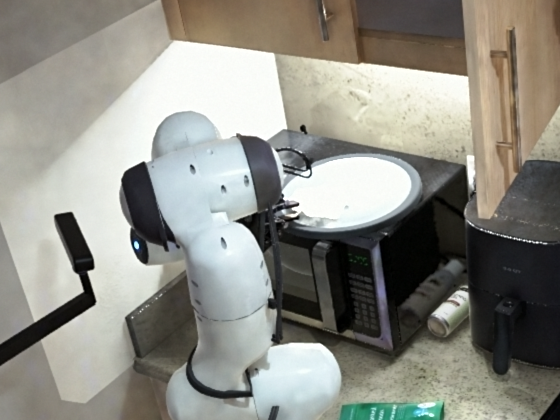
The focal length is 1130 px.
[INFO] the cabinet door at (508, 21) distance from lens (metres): 1.5
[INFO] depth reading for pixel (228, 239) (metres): 1.5
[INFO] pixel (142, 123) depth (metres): 2.3
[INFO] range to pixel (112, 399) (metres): 2.3
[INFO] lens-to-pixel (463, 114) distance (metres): 2.3
